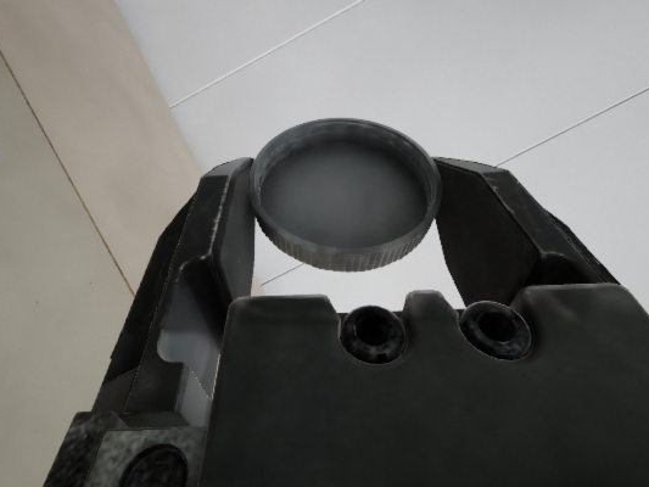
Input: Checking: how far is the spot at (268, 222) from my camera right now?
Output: 83 mm
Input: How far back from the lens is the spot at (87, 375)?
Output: 235 mm
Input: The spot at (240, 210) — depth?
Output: 80 mm
